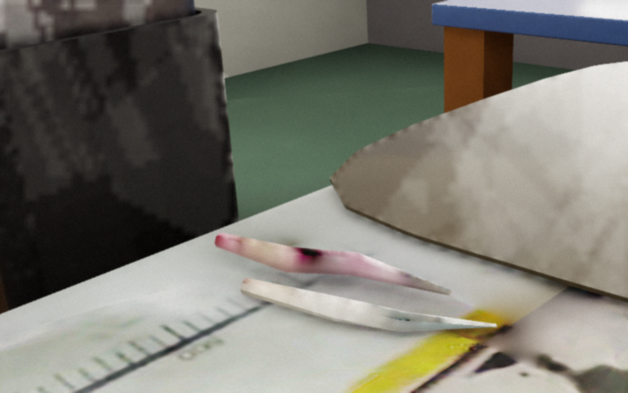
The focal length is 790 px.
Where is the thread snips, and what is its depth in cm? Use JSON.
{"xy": [308, 258], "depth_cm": 22.2}
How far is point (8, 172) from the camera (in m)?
0.361
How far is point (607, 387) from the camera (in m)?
0.173
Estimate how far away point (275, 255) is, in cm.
22.4
